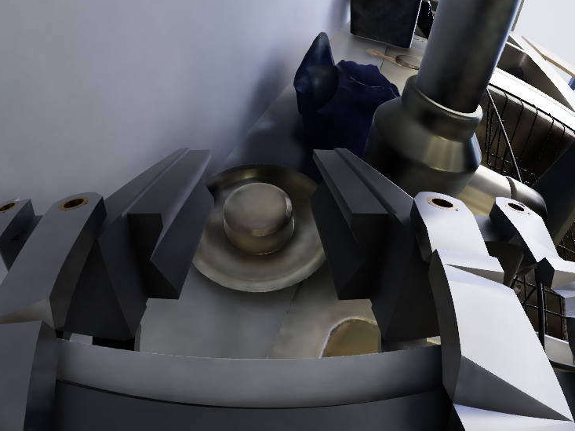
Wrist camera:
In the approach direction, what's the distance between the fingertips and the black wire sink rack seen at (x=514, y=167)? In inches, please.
3.5
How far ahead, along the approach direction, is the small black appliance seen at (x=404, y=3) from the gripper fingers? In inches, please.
11.0
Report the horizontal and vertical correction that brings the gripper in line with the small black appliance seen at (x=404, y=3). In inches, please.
right by 7.0, then up by 6.3
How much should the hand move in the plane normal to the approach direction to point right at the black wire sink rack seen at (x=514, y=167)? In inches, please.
right by 8.4, then down by 0.5
